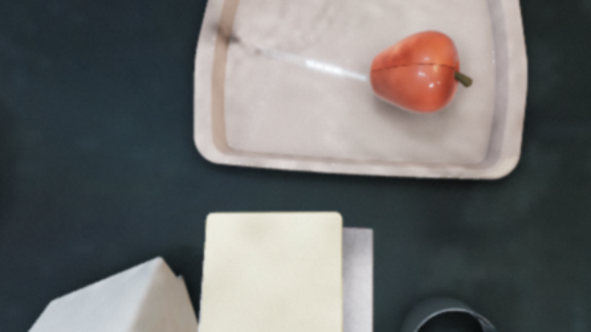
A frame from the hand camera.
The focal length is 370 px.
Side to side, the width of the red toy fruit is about 5.4 cm.
